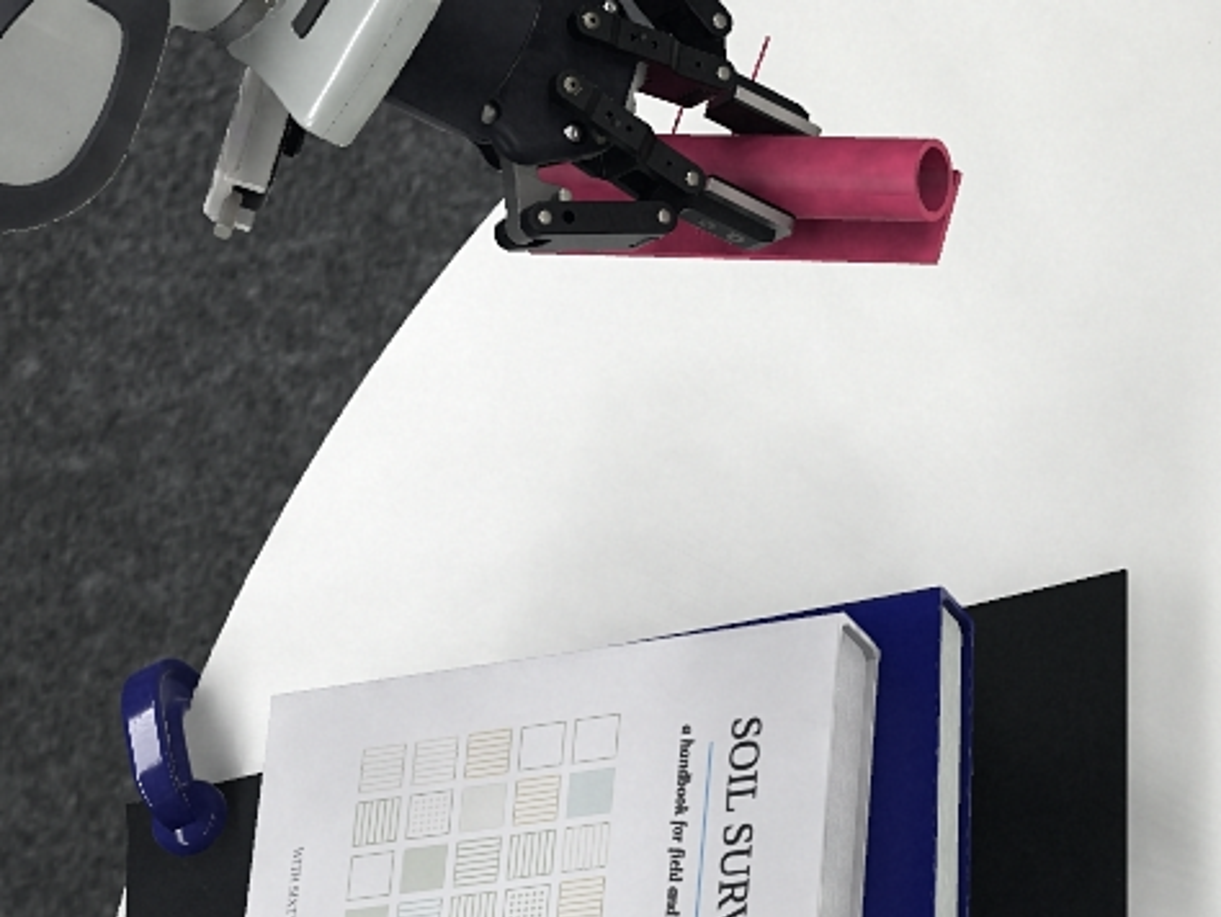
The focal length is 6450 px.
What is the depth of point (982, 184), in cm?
253.8
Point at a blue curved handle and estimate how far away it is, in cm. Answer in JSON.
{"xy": [163, 740], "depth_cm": 254.6}
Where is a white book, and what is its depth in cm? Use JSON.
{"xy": [704, 915], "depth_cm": 229.9}
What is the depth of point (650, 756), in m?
2.34
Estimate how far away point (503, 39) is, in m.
2.19
